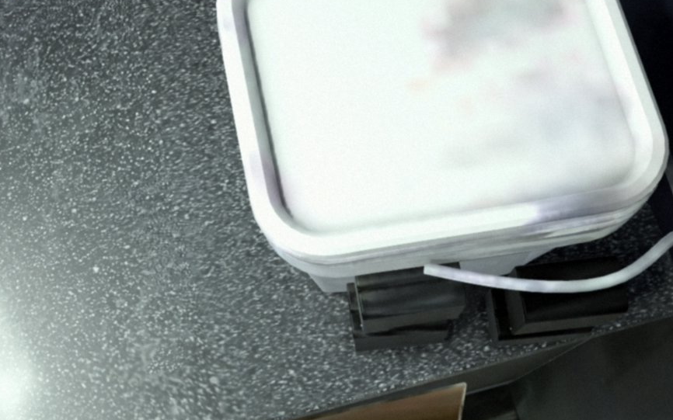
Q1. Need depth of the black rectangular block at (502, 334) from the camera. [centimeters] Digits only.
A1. 61.1

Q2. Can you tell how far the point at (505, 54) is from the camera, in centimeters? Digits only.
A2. 45.9

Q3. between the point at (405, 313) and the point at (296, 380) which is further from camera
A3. point at (296, 380)

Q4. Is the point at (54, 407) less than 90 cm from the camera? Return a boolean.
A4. true

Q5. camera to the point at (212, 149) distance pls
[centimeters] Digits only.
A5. 70.3

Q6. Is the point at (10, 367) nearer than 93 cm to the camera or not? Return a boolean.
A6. true

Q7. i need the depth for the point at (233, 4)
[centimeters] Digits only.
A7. 46.1

